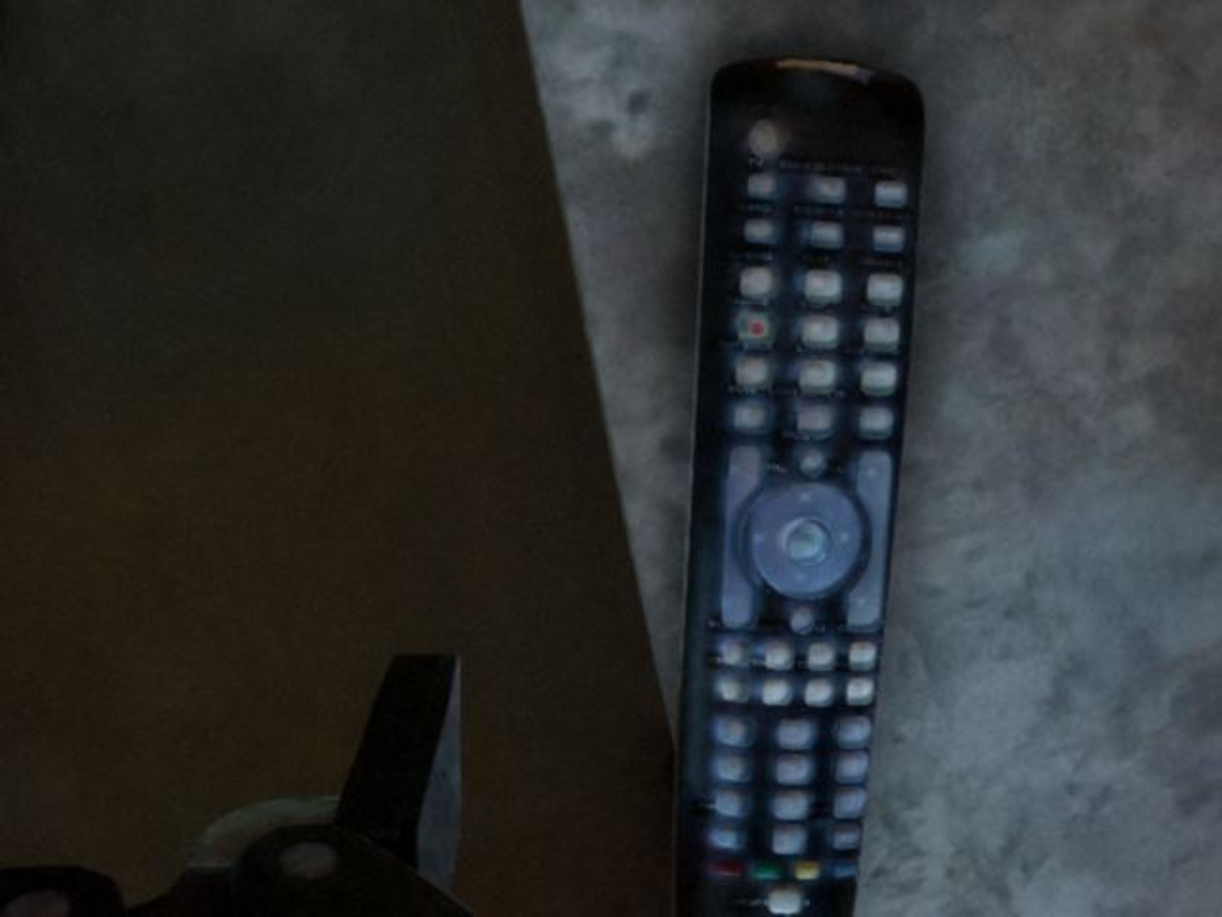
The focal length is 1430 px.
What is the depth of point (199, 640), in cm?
89.9
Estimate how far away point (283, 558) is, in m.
0.89
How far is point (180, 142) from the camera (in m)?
0.84
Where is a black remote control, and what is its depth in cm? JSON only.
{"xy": [823, 490], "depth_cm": 31.3}
